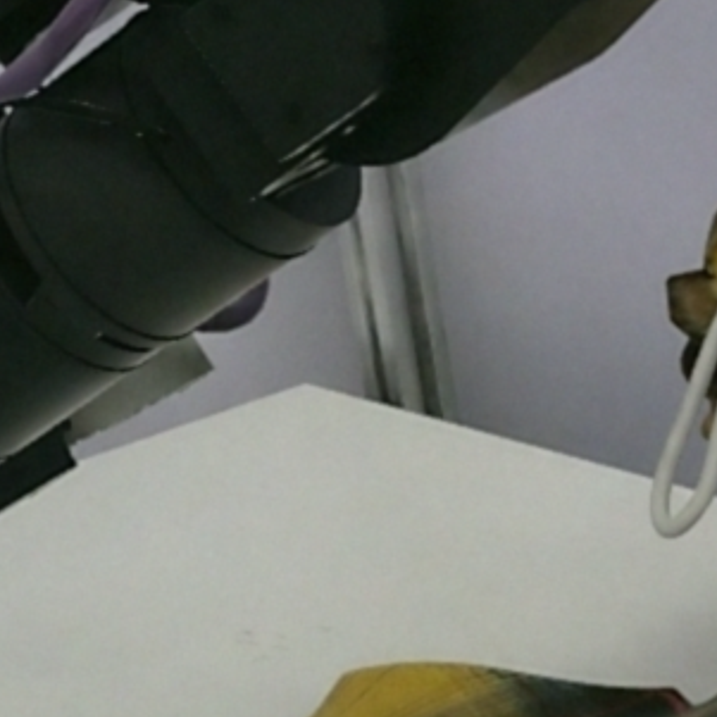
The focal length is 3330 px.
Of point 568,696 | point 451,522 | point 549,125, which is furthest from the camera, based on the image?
point 549,125

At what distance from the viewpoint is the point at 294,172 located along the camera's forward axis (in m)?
0.613

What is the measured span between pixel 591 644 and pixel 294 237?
436mm

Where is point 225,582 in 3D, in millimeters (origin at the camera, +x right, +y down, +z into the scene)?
(-46, 78, 1169)

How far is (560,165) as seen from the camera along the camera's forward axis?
4.222ft

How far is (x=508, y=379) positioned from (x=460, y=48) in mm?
781

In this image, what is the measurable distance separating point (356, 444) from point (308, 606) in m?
0.175

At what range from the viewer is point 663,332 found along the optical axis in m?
1.262

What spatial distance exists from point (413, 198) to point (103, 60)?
28.75 inches

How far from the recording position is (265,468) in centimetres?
128.8

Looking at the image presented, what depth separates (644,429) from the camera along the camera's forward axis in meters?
1.290

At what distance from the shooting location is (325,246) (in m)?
1.394

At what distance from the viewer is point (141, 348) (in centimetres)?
66.7

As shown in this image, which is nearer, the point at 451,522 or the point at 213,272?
the point at 213,272

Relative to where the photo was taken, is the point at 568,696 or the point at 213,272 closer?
the point at 213,272

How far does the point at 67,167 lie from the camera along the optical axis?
641 mm

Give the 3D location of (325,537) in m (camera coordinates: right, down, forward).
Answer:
(-0.012, 0.064, 1.198)
